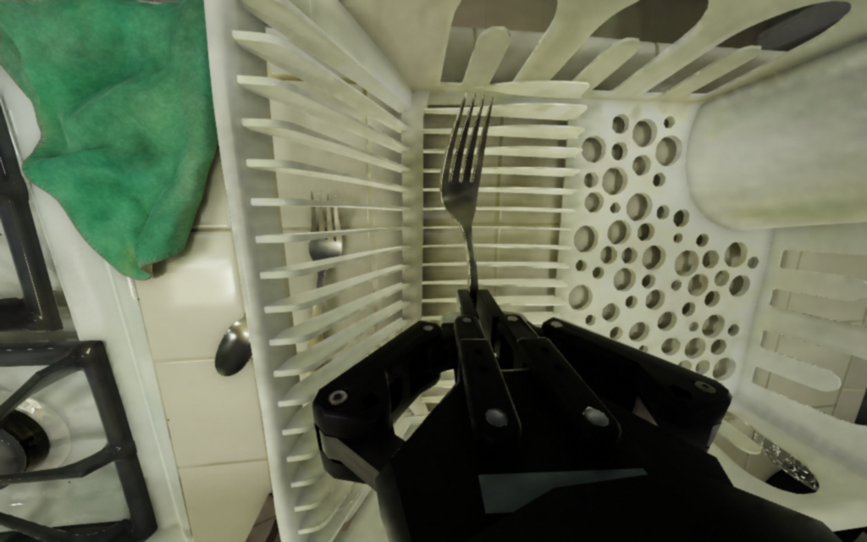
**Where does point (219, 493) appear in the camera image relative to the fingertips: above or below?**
Below

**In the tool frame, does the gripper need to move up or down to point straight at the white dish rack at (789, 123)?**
Up

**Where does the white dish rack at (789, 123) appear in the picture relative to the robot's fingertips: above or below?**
Above

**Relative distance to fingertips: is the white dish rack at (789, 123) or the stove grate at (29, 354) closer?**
The white dish rack

